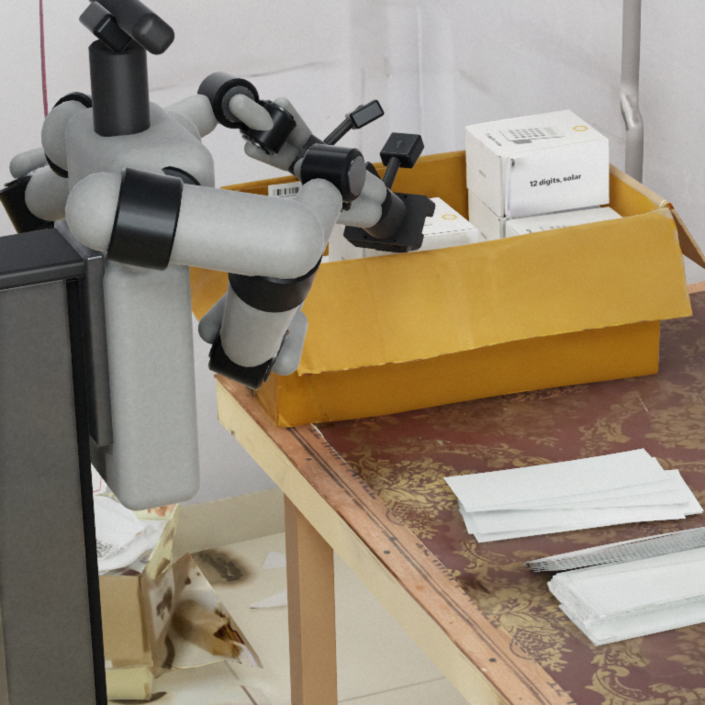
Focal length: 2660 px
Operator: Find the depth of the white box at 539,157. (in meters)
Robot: 3.43 m.
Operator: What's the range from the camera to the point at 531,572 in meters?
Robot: 2.96 m.
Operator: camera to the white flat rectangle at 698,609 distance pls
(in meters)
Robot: 2.86 m.
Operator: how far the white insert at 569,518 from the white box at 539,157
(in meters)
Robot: 0.58 m.
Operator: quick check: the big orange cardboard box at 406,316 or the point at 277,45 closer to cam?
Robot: The big orange cardboard box at 406,316.
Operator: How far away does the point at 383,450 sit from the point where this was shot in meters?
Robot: 3.25 m.
